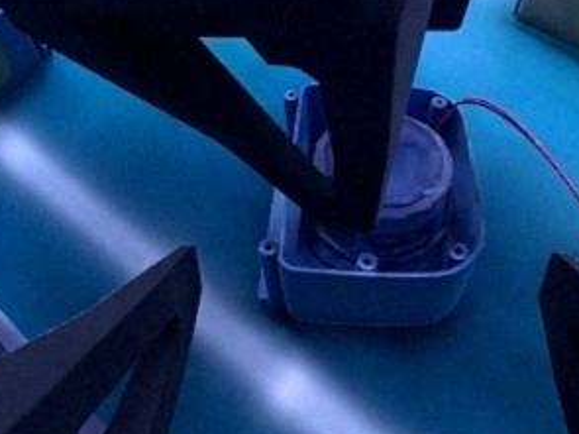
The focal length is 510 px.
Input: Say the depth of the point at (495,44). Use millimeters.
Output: about 248 mm
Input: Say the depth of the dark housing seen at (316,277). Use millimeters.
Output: about 143 mm
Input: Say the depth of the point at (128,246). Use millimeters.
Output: about 194 mm
